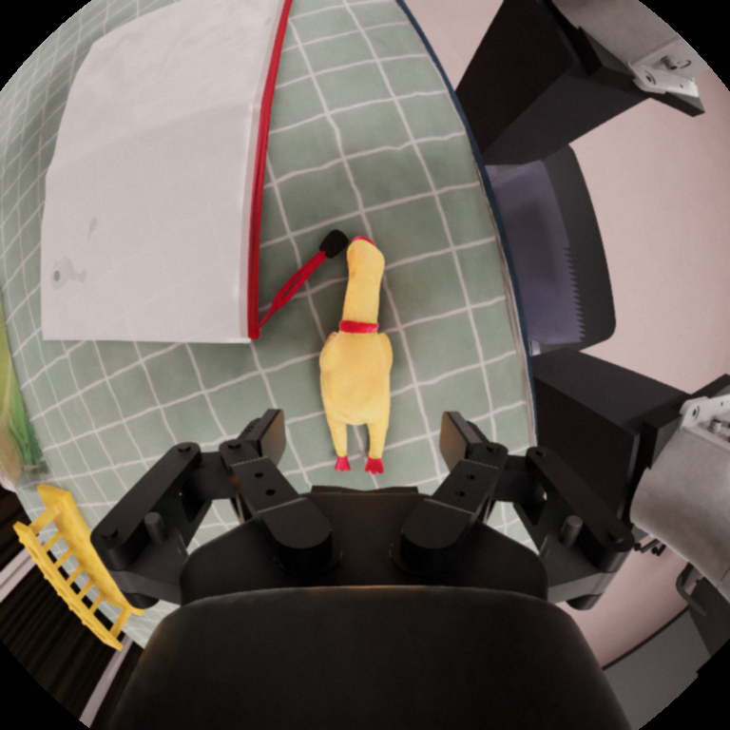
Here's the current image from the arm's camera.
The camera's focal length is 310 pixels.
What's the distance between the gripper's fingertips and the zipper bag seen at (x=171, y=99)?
approximately 0.276 m

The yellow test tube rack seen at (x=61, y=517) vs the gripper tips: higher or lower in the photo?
lower

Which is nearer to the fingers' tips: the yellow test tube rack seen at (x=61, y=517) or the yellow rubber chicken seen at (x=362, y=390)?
the yellow rubber chicken

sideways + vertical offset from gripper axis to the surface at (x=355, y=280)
0.004 m to the left and 0.071 m up

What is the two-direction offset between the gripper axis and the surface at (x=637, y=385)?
0.366 m to the right and 0.032 m down

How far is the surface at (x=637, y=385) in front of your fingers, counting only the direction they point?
approximately 0.149 m

